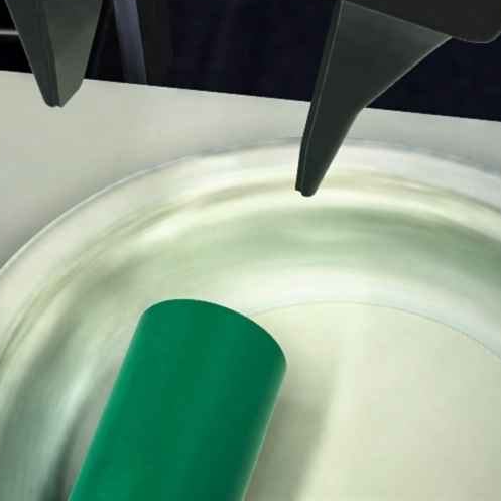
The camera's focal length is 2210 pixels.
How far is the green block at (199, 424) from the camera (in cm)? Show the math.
Physical span ~ 2.9 cm
Edges: (111, 390), (261, 448)
Apparent span = sqrt((261 - 111)**2 + (448 - 390)**2) = 161 px
Depth = focal length * physical span / apparent span = 2210 * 2.9 / 161 = 39.8 cm
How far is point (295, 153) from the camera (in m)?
0.441
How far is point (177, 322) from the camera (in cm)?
40.3
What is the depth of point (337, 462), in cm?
40.9
